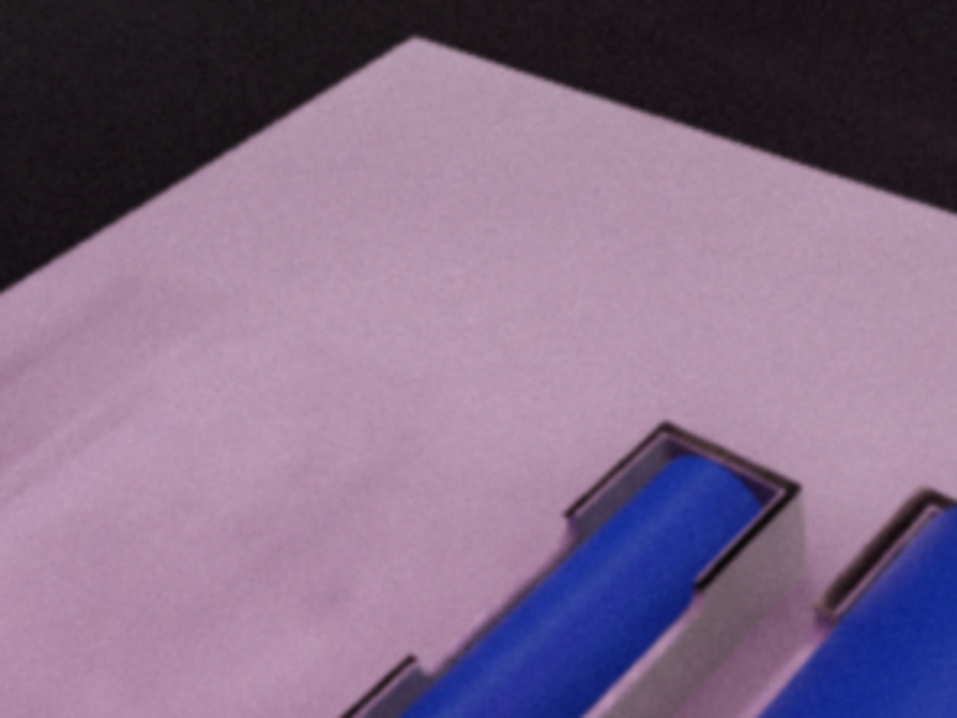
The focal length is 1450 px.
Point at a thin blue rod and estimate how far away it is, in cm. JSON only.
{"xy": [538, 651], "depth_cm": 13.1}
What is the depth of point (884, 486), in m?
0.16
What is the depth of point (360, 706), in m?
0.13
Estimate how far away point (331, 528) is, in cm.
16.7
